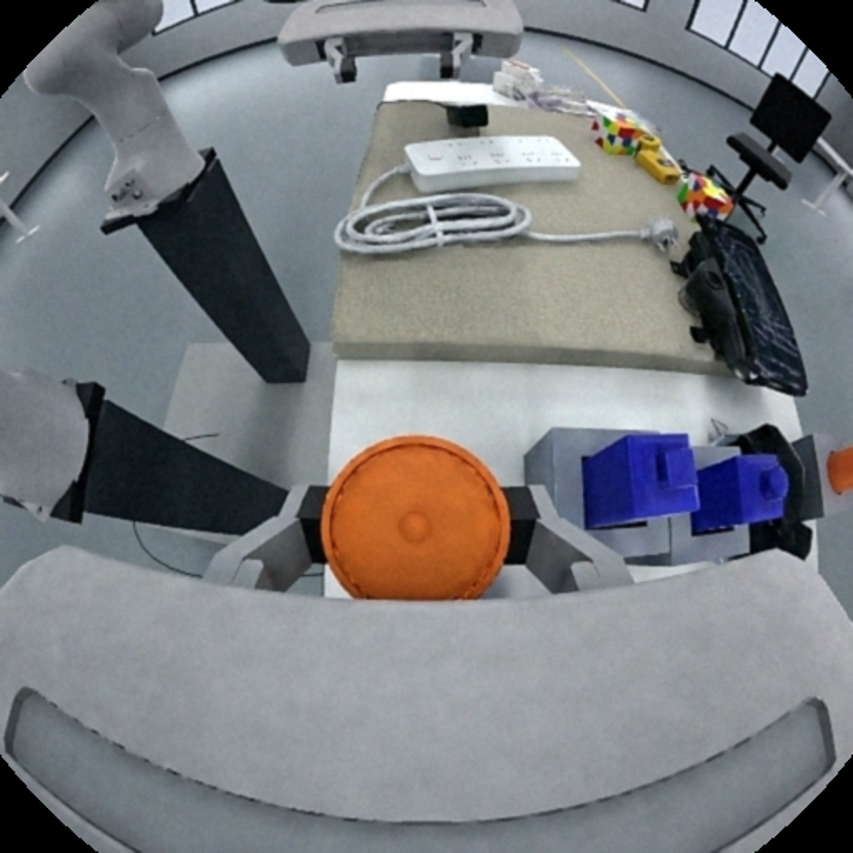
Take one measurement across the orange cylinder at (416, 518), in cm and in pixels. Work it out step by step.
True size ≈ 4.6 cm
Edge pixels: (321, 518), (509, 518)
Size in pixels = 509 - 321 = 188 px
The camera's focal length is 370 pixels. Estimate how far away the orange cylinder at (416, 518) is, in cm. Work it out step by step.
Depth = focal length × true size / size in pixels = 370 × 4.6 / 188 = 9.1 cm
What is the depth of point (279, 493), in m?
0.922
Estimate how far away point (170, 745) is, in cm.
2.9
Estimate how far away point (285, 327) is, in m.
0.960
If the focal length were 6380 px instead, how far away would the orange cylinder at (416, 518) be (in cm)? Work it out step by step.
Depth = focal length × true size / size in pixels = 6380 × 4.6 / 188 = 156.1 cm
